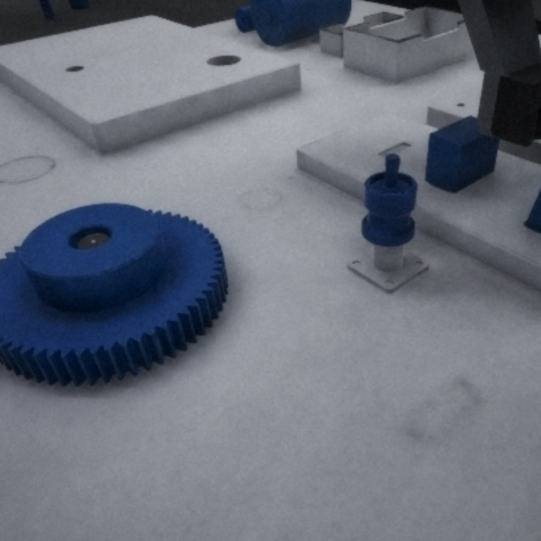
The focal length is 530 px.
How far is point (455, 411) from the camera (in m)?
0.11
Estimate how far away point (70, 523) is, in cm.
9.6
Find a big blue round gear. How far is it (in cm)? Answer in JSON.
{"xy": [45, 318], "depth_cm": 12.4}
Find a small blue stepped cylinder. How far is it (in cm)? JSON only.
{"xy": [386, 226], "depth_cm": 13.5}
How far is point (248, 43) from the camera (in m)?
0.34
